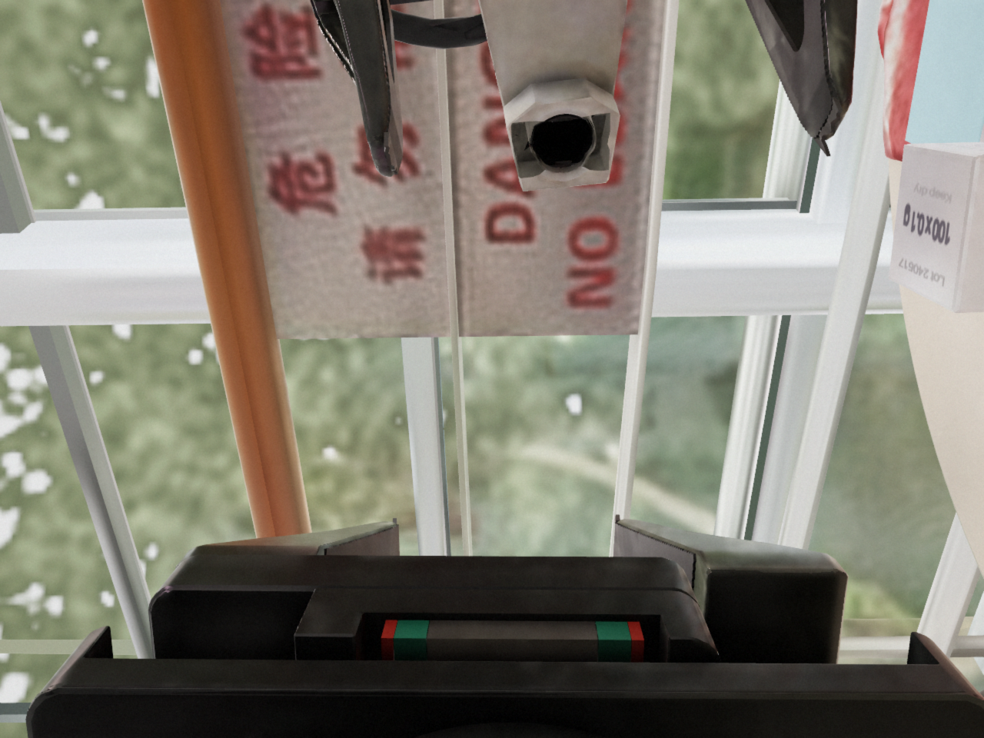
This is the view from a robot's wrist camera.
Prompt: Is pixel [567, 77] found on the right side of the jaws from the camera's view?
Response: yes

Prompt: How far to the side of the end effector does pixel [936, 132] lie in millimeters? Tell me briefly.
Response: Best guess: 171 mm to the right.

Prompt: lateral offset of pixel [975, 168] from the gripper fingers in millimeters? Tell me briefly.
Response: About 122 mm to the right.

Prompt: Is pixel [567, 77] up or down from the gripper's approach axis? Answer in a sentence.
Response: It's up in the gripper's frame.

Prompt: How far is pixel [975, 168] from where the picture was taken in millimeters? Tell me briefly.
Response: Close to 234 mm.

